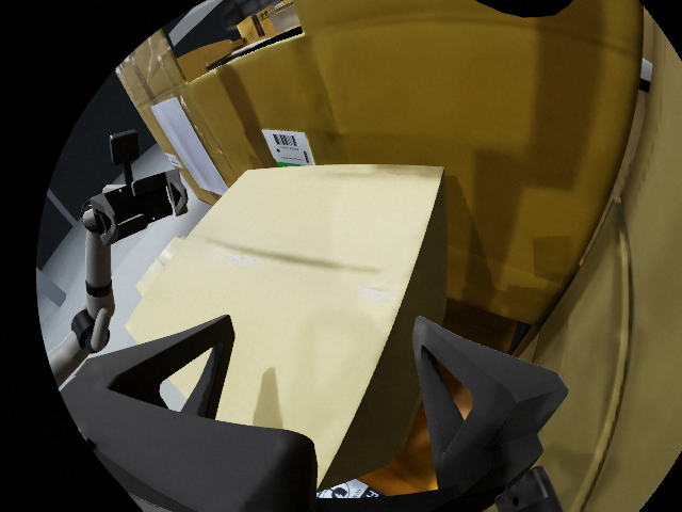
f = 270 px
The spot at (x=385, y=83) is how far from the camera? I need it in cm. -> Approximately 20.2 centimetres.
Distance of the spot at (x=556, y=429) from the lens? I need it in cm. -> Around 12.0 centimetres.
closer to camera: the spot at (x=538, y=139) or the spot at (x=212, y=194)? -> Looks like the spot at (x=538, y=139).
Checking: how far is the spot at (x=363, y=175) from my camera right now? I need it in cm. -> It's 24.1 centimetres away.
